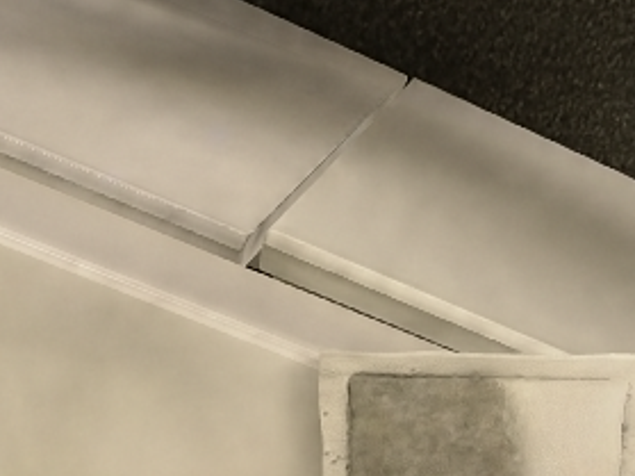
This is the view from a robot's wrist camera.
Relative to the camera, the packet at (x=549, y=449) sits at a depth of 6.9 inches.
Of pixel (x=64, y=278) and pixel (x=604, y=35), the one sitting further away is pixel (x=604, y=35).
In camera coordinates, pixel (x=547, y=329) has a depth of 10.1 inches.
The picture puts pixel (x=410, y=130) at a depth of 21.2 inches.
The distance between the camera and pixel (x=153, y=174) comes out to 10.4 inches.
The range from the camera to pixel (x=228, y=146) is 13.0 inches.
In camera coordinates, pixel (x=479, y=103) has a depth of 40.7 inches.
The distance of the packet at (x=549, y=449) from pixel (x=410, y=130) is about 15.2 inches.
